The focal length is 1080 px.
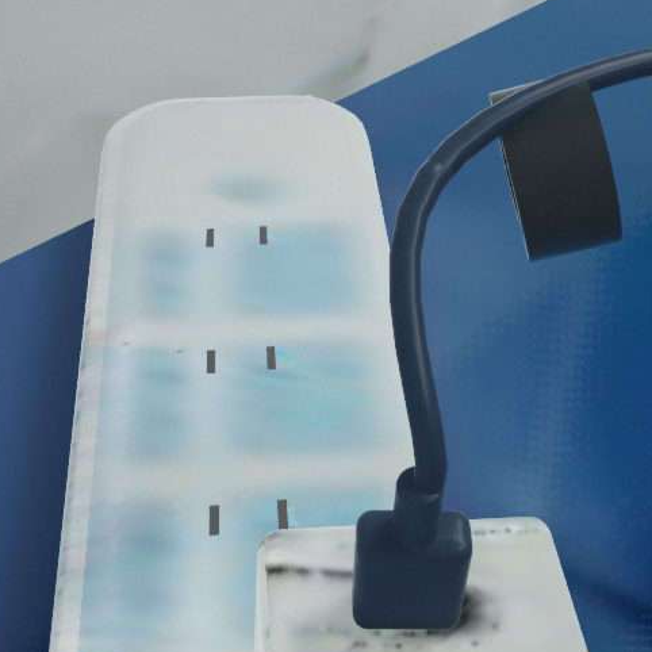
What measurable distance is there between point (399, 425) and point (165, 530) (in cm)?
5.4

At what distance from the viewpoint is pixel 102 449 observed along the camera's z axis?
230mm

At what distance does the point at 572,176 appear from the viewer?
5.08 inches

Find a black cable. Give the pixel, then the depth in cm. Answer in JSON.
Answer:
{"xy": [576, 161], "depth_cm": 12.9}

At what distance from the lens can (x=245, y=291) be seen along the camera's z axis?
26.3 centimetres

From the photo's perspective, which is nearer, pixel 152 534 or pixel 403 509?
pixel 403 509

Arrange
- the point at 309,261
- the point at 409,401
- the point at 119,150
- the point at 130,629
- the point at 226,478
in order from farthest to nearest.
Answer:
the point at 119,150 > the point at 309,261 > the point at 226,478 > the point at 130,629 > the point at 409,401

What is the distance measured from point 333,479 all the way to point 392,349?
0.039m

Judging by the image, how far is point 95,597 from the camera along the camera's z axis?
0.676 ft

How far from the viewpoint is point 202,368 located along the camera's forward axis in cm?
24.6

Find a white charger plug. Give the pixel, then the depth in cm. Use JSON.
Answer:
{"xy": [386, 632], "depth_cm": 14.2}

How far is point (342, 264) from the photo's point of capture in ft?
0.888

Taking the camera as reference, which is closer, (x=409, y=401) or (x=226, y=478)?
(x=409, y=401)

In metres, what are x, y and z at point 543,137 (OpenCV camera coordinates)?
(0.026, -0.023, 0.130)

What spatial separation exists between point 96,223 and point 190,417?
7.3 cm

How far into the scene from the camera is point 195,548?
0.701 feet

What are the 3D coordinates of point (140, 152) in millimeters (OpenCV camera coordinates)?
(-52, -48, 302)

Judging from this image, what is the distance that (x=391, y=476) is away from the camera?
22.6 centimetres
